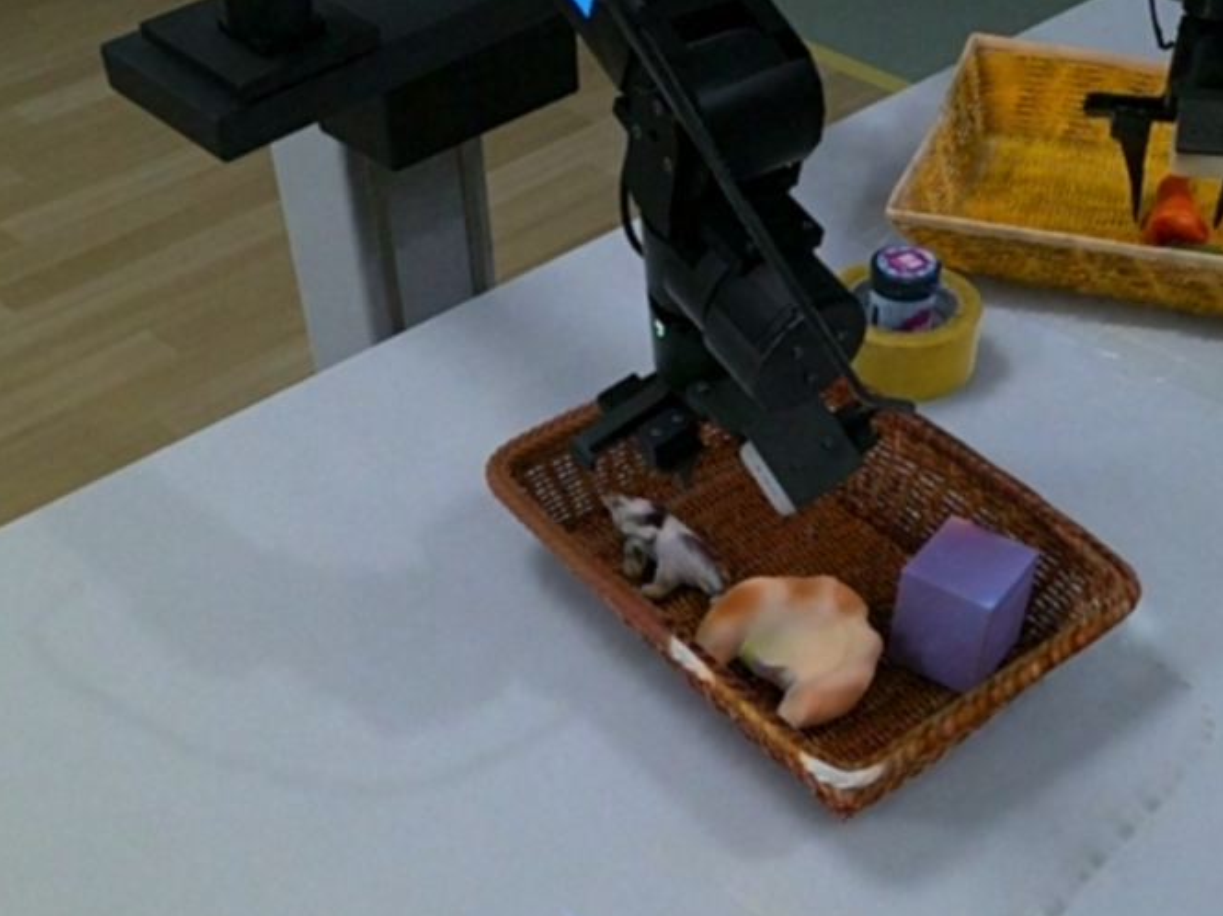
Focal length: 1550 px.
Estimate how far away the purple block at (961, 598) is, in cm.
88.2
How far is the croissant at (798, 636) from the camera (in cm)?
88.2
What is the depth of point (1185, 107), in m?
1.116
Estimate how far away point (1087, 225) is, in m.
1.246
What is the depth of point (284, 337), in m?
2.477
